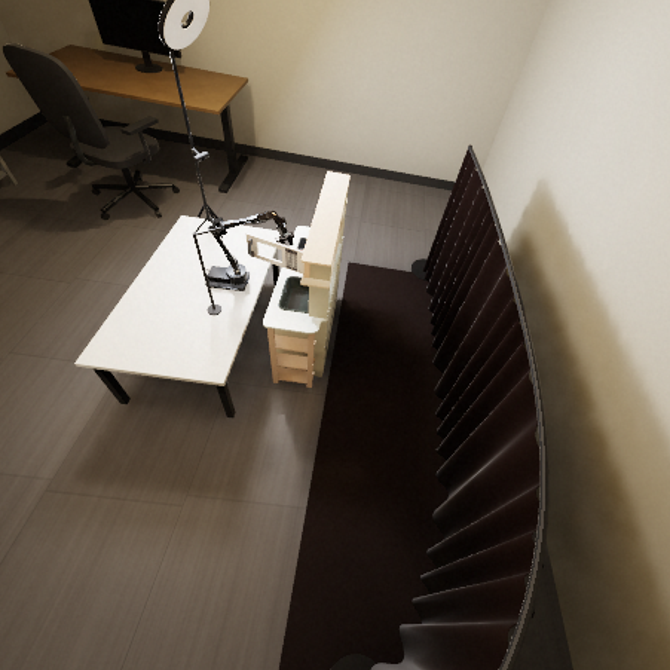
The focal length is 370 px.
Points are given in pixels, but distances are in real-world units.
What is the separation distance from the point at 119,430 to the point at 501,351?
1.883 metres

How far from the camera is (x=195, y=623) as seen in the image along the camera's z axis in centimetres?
157.8

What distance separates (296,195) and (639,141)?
2645mm

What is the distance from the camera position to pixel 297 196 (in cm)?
338.0

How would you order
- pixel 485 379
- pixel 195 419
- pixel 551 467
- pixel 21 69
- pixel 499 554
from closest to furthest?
pixel 499 554 → pixel 485 379 → pixel 551 467 → pixel 195 419 → pixel 21 69

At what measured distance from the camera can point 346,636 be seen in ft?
5.099

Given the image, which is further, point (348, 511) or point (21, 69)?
point (21, 69)

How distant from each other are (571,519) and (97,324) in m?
2.766

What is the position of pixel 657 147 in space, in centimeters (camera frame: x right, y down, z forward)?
(130.2, -75.6, 128.9)

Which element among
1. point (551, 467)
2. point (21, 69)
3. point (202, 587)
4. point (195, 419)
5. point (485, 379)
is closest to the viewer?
point (485, 379)

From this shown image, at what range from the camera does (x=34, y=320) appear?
2.384 meters

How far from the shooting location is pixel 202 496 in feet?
6.051

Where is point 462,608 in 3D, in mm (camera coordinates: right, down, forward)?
(399, 827, 1140)

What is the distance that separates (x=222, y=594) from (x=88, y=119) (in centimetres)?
272.1

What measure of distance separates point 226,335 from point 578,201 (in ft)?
6.439

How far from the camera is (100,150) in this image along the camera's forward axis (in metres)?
2.690

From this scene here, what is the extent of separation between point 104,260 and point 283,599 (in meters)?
2.394

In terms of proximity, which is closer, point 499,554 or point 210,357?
point 499,554

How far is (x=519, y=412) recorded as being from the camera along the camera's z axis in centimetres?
119.6

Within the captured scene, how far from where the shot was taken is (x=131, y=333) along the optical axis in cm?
183.8

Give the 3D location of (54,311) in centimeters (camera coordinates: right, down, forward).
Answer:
(-168.9, -16.3, 243.1)

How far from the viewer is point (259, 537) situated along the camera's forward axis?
175.5 cm
